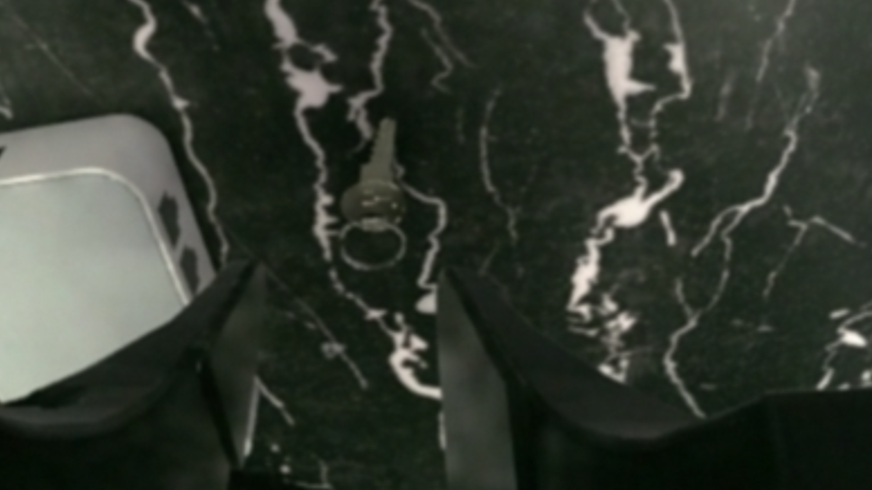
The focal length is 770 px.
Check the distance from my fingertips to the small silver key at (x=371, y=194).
~3.2 cm
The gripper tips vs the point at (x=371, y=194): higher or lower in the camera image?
lower
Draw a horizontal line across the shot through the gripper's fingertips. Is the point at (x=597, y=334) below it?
yes
